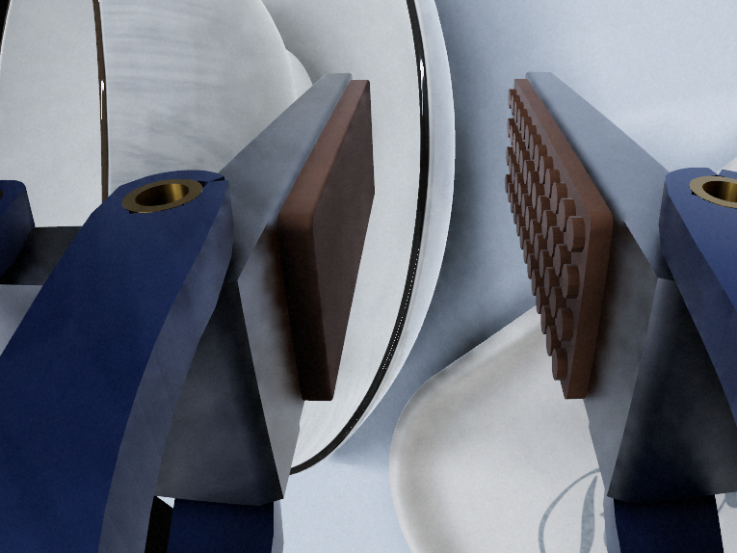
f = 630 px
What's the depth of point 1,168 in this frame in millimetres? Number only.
177
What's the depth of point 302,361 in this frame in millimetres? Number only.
59
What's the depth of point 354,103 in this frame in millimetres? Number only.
83
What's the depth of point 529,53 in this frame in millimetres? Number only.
128
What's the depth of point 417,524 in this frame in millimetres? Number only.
157
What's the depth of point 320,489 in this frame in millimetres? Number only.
208
